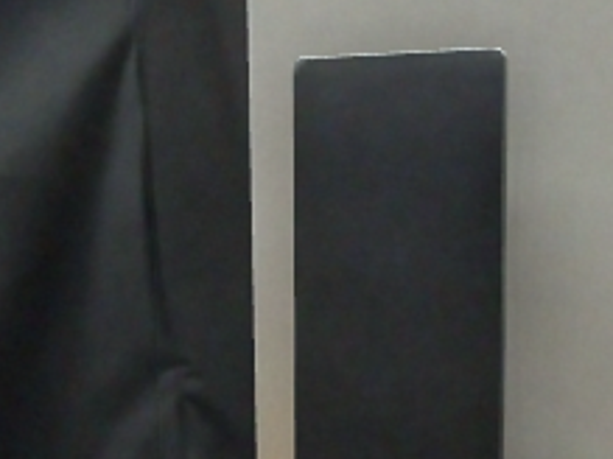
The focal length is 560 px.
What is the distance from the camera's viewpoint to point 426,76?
0.075 metres

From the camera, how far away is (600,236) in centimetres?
9.9

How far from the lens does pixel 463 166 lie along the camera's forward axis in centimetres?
7.3

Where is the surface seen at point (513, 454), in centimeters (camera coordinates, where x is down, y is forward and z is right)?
(4.5, 10.3, 4.3)

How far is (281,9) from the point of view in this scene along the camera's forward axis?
0.119 m

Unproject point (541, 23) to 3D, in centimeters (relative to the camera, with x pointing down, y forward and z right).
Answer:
(-3.9, 10.2, 4.7)

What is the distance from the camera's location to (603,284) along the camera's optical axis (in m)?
0.098

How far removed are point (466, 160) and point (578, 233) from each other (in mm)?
42

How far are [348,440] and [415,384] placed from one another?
1.3 cm

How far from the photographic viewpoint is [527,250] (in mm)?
103

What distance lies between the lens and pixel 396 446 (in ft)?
0.249

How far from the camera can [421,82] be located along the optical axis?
75mm

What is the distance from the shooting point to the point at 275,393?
119 mm

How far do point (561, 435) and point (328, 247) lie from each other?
2.50 inches

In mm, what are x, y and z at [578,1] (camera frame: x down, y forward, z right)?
(-42, 100, 53)
